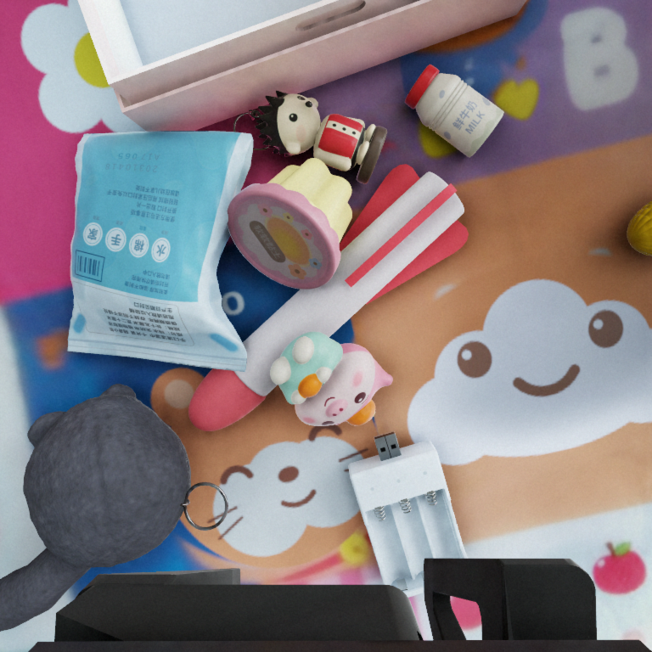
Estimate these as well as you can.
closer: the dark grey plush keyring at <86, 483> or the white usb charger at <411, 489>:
the dark grey plush keyring
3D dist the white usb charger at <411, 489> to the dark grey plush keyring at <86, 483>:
15.7 centimeters
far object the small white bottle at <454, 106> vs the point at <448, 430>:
the point at <448, 430>
